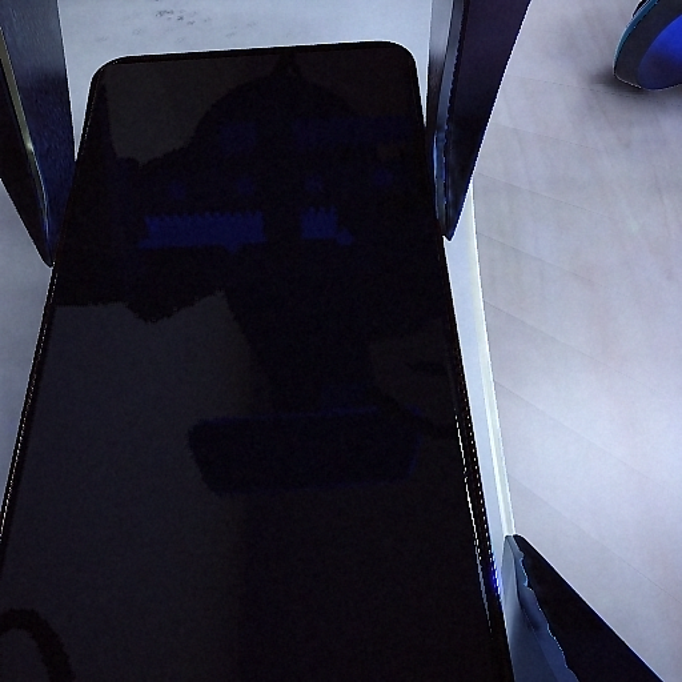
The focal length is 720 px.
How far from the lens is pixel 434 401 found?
11.2 centimetres

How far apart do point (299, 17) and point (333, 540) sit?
0.23 m

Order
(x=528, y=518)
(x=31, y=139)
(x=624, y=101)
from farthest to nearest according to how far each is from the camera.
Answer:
(x=624, y=101), (x=528, y=518), (x=31, y=139)

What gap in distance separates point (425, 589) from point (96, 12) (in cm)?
26.1

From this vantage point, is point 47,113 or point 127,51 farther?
point 127,51

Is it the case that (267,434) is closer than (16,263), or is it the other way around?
(267,434)

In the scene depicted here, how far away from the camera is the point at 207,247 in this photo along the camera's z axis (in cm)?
13.0

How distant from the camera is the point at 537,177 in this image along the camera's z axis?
1.028 ft

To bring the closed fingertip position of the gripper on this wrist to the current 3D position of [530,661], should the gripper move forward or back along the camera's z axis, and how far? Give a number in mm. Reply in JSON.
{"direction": "back", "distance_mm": 21}

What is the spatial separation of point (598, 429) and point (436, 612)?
0.567ft

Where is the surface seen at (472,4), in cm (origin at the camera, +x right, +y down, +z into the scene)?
(2.2, -5.6, 11.8)

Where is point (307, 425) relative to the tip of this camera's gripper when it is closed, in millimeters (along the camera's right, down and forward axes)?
(8, -21, 3)

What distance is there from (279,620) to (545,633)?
0.112 feet

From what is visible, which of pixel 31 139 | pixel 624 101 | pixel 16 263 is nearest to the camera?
pixel 31 139

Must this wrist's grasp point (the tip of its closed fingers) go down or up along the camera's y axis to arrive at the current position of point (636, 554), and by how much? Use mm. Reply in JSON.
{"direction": "down", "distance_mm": 33}

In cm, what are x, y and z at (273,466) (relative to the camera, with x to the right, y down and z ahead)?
(-1.0, 1.9, 10.7)

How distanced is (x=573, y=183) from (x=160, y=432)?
0.25 metres

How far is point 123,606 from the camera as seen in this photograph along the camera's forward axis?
0.10 meters

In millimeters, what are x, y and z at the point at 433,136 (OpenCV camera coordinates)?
(17, -37, 128)

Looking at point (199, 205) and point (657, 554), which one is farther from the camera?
point (657, 554)

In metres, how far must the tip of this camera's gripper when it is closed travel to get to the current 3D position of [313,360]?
0.03

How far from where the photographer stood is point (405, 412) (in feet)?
0.36

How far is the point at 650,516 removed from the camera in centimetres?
23.4

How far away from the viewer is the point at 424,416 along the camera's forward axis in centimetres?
11.1

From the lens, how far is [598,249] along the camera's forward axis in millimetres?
293

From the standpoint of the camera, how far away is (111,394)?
0.376 feet

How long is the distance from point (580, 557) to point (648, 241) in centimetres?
13.9
